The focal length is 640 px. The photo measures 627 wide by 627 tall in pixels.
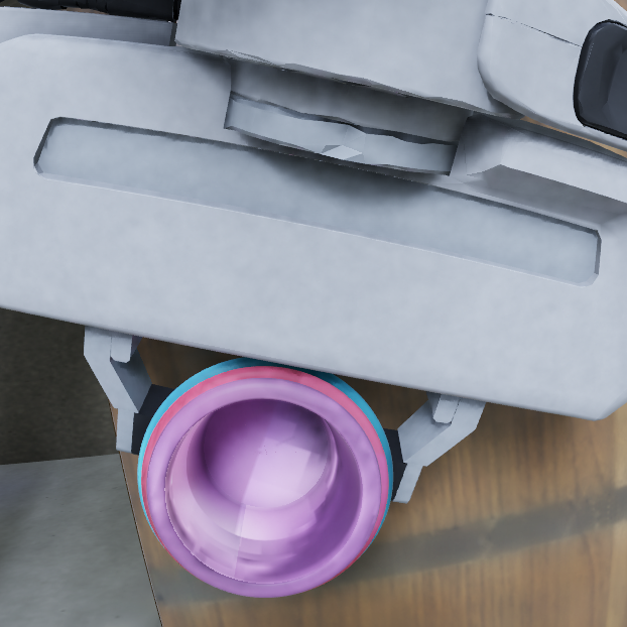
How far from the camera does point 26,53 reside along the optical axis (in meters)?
0.13

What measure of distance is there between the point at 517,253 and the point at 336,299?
4.7cm

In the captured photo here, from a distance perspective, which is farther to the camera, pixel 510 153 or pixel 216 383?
pixel 216 383

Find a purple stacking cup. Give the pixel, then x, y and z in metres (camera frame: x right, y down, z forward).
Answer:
(292, 451), at (-0.007, 0.047, 0.215)

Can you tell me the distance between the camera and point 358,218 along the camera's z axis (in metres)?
0.15

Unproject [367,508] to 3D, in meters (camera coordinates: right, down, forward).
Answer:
(0.015, 0.054, 0.171)

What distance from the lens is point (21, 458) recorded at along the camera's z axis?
44.63 inches

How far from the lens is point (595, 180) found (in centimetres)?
13.4

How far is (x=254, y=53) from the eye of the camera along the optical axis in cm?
11.4

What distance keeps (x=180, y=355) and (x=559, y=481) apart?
173 millimetres

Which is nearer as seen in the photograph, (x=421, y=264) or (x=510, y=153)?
(x=510, y=153)

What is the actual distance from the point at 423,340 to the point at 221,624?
183 mm

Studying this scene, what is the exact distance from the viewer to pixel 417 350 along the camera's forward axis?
16.2cm

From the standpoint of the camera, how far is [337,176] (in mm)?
147

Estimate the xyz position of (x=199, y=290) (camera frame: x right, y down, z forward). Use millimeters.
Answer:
(-28, -6, 156)

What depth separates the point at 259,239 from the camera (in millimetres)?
151
